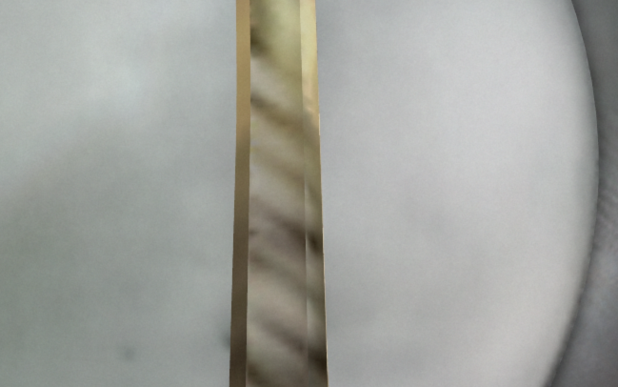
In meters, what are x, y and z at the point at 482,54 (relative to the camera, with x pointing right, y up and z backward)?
(0.032, 0.026, -0.184)

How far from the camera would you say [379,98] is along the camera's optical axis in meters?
0.183

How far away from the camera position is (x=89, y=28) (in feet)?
0.603

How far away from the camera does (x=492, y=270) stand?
0.180m

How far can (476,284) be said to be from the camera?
0.590 feet

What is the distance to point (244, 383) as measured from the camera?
8.0cm

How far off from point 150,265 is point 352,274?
3.6 cm

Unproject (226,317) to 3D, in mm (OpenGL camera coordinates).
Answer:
(-15, -22, -178)

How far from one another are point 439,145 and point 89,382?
7.6 centimetres

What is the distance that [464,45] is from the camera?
0.184 meters

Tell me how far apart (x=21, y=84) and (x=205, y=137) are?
0.035m

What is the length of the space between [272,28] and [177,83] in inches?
3.40

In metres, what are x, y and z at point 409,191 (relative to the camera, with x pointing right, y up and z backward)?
(0.018, 0.000, -0.181)

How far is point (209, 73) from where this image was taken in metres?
0.183

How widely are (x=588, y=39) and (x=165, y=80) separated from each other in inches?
3.08

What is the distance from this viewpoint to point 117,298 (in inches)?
7.02

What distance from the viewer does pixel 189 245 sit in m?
0.179

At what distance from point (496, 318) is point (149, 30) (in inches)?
3.23
